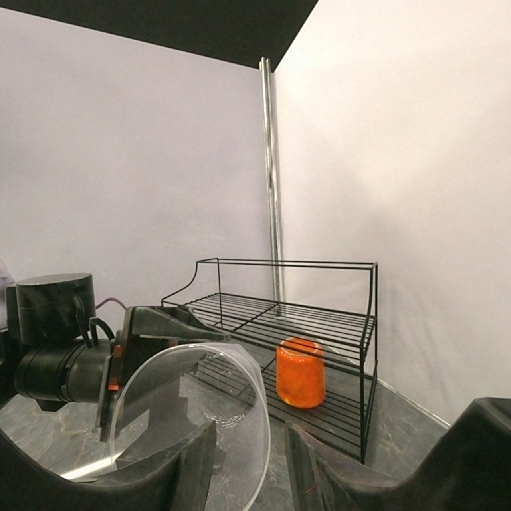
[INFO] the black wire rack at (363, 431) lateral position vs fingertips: Right: 13.8 cm
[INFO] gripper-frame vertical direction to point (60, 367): Down
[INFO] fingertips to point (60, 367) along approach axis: 8.2 cm
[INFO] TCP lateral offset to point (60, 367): Left: 17.6 cm
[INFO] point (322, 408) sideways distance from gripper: Right: 12.2 cm
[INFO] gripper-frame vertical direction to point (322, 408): Down
